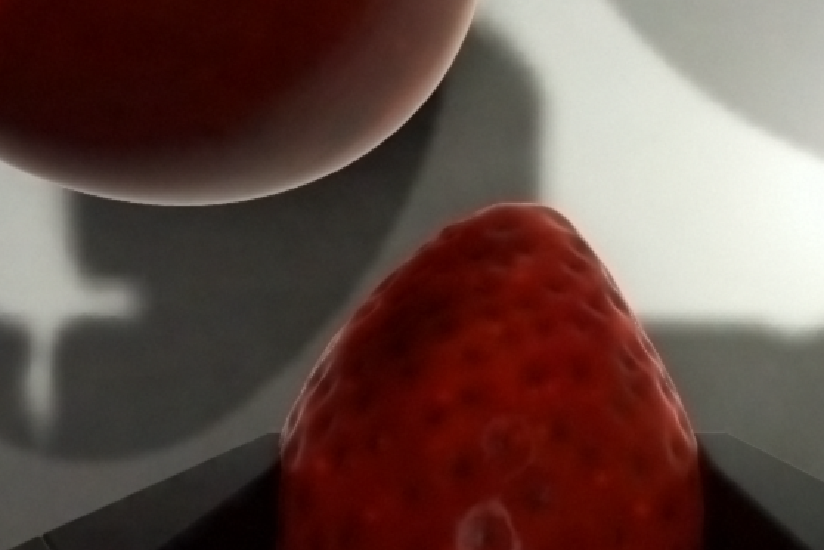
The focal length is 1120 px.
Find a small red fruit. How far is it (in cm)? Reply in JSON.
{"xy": [412, 509], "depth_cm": 9.1}
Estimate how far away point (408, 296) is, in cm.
10.4
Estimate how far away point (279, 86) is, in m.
0.120
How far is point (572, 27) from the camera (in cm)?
17.7
